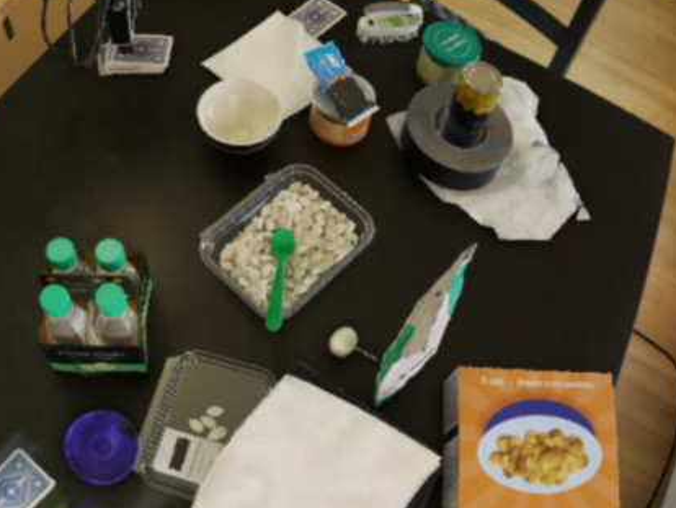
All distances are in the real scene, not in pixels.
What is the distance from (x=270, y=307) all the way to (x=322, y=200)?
17.3 cm

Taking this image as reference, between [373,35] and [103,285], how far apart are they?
0.623m

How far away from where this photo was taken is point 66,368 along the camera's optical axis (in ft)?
2.517

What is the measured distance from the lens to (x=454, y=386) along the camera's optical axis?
0.813 metres

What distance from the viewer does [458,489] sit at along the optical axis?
29.33 inches

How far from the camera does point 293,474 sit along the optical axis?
694 millimetres

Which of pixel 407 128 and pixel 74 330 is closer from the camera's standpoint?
pixel 74 330

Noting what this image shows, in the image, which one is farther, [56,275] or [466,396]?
[466,396]

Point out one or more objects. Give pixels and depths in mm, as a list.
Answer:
- orange box (547,490): 757 mm
- chair (591,4): 1310 mm
- cream bowl (219,113): 964 mm
- clear plastic container (263,195): 876 mm
- dark grey tape roll (467,173): 952 mm

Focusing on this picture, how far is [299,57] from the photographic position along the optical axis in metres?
1.054

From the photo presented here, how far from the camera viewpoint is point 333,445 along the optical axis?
28.22 inches

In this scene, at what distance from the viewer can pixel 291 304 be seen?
2.796 ft

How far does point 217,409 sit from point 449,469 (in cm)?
27.3

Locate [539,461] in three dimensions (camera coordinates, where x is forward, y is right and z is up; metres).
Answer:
(0.771, 0.234, -0.229)

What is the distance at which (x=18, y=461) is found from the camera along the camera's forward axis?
2.411 ft

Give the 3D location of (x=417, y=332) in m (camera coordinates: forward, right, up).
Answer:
(0.683, 0.077, -0.074)

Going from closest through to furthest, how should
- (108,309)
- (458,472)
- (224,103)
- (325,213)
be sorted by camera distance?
(108,309)
(458,472)
(325,213)
(224,103)

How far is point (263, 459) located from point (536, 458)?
0.310 meters
